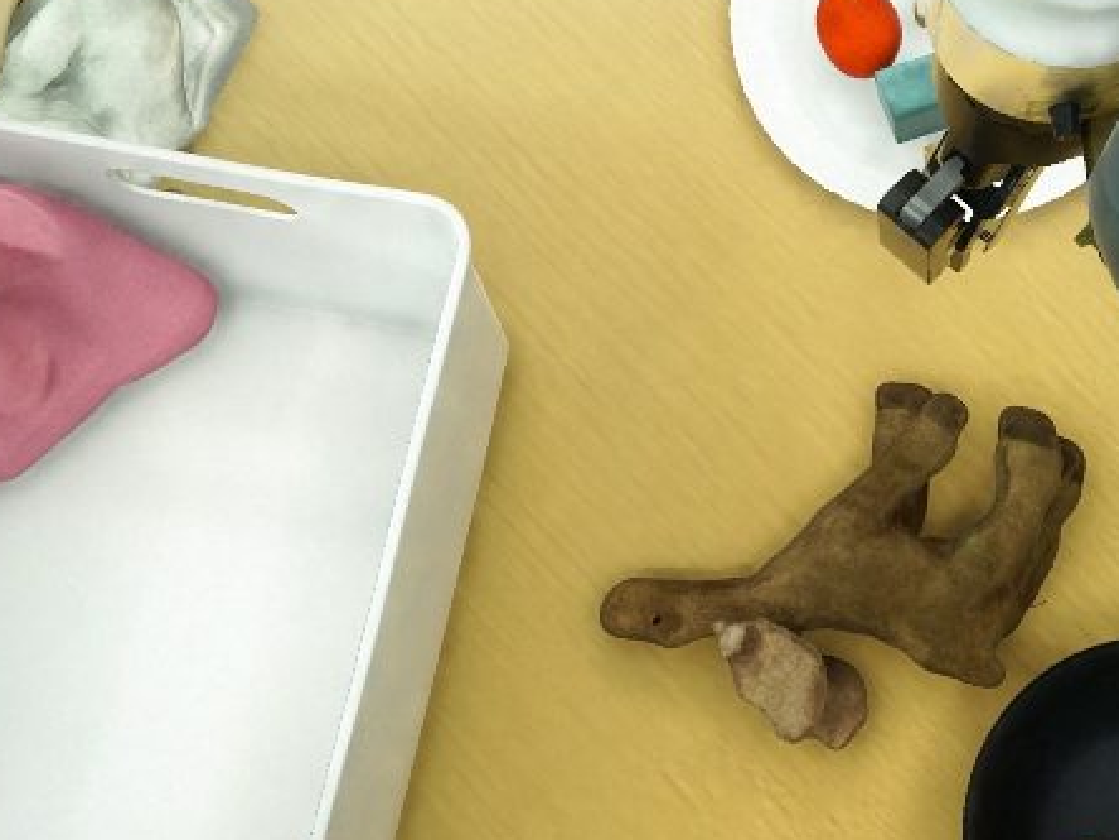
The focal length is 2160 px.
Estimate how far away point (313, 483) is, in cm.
104.0
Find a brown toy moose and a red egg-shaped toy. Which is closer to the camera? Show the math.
Brown toy moose: pixel (1037, 483), depth ≈ 95.6 cm
Red egg-shaped toy: pixel (853, 49), depth ≈ 106.3 cm
Depths: 95.6 < 106.3
Answer: brown toy moose
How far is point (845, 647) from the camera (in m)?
0.994
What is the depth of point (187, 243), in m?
1.036
